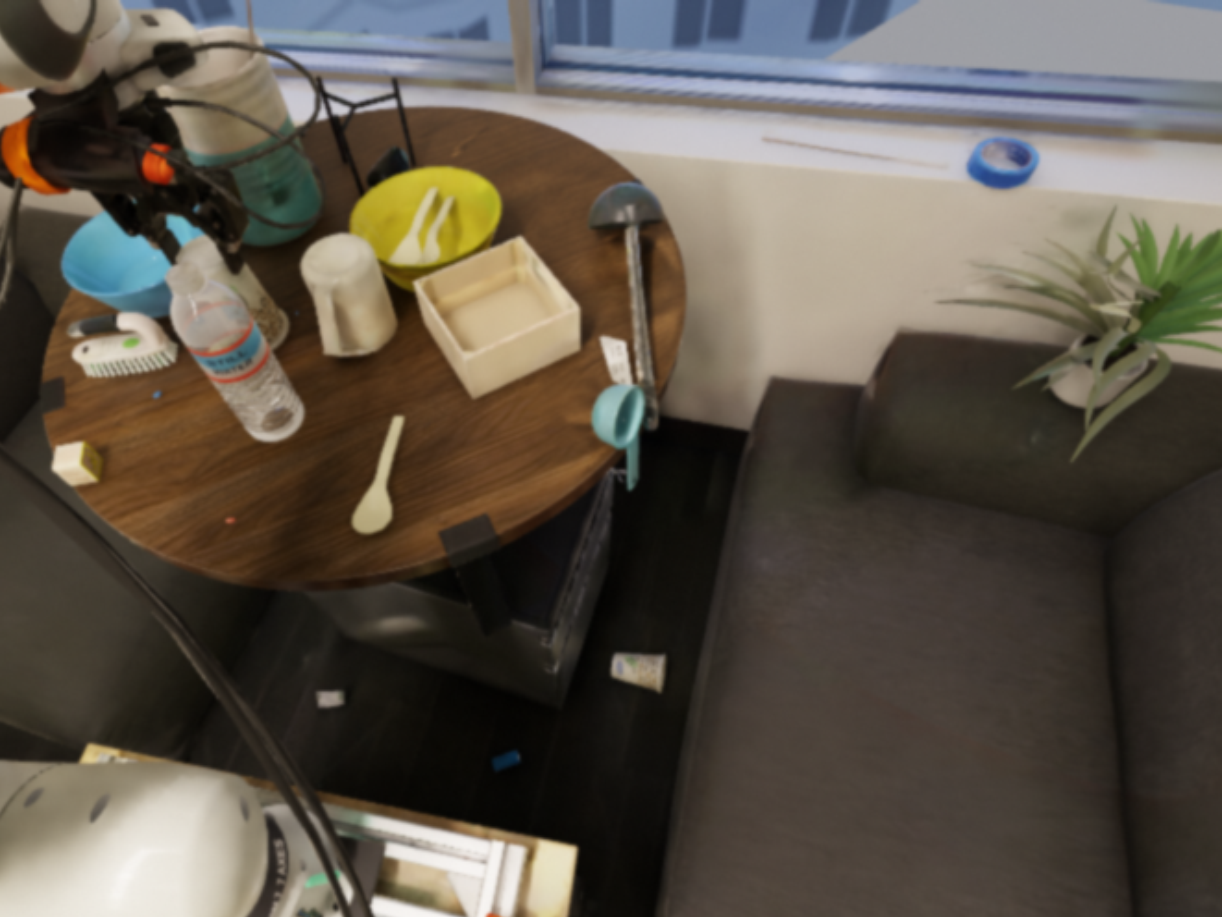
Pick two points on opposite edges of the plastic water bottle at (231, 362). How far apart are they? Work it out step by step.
Actual size ≈ 6.3 cm
Edge pixels: (209, 378), (265, 340)
Size in pixels = √((265 − 209)² + (378 − 340)²) = 68 px
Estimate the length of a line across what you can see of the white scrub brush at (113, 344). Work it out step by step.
Actual size ≈ 10.8 cm
Edge pixels: (74, 350), (168, 337)
Size in pixels = √((168 − 74)² + (350 − 337)²) = 95 px
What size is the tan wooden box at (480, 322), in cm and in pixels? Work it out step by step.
Actual size ≈ 14.7 cm
Edge pixels: (436, 343), (561, 285)
Size in pixels = √((561 − 436)² + (343 − 285)²) = 138 px
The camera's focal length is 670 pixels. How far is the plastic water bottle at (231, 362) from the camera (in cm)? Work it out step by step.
Distance = focal length × actual size ÷ size in pixels = 670 × 6.3 ÷ 68 = 62.1 cm
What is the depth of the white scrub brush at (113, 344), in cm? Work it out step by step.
Distance = focal length × actual size ÷ size in pixels = 670 × 10.8 ÷ 95 = 76.2 cm
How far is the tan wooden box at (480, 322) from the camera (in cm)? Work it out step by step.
Distance = focal length × actual size ÷ size in pixels = 670 × 14.7 ÷ 138 = 71.4 cm
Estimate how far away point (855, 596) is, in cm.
124.3
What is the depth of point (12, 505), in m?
1.523
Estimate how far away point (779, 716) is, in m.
1.164
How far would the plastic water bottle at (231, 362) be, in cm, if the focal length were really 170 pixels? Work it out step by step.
Distance = focal length × actual size ÷ size in pixels = 170 × 6.3 ÷ 68 = 15.8 cm
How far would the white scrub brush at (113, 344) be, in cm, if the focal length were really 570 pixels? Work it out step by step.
Distance = focal length × actual size ÷ size in pixels = 570 × 10.8 ÷ 95 = 64.8 cm
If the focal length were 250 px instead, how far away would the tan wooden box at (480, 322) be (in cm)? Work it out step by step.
Distance = focal length × actual size ÷ size in pixels = 250 × 14.7 ÷ 138 = 26.6 cm
